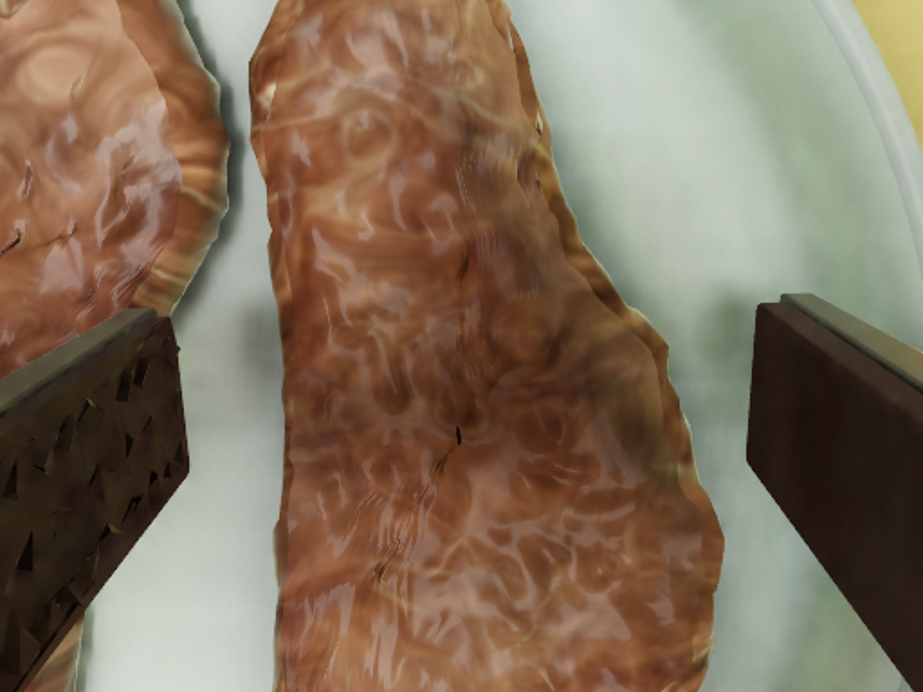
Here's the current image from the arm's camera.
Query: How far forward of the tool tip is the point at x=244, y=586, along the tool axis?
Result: I'd say 2.4 centimeters.
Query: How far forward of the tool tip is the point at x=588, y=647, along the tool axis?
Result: I'd say 0.9 centimeters.
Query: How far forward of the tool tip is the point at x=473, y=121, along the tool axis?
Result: I'd say 2.7 centimeters.
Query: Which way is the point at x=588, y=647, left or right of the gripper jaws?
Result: My answer: right.
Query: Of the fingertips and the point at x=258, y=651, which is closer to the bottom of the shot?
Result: The point at x=258, y=651 is nearer the bottom of the shot than the fingertips.
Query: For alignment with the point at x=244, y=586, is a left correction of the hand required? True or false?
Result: True.
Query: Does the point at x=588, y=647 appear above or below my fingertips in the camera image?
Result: In the camera image, the point at x=588, y=647 is below the fingertips.
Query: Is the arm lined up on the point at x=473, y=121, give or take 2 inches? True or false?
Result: True.
